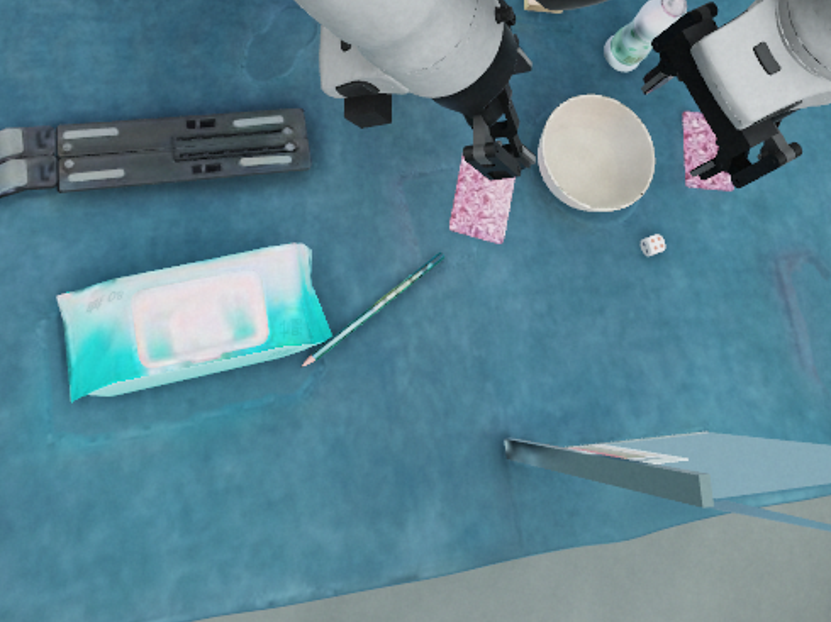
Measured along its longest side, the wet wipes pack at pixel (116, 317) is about 206 millimetres.
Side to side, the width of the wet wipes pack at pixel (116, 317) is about 94 millimetres.
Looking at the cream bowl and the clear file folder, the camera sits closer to the clear file folder.
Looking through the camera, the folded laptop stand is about 729 millimetres away.
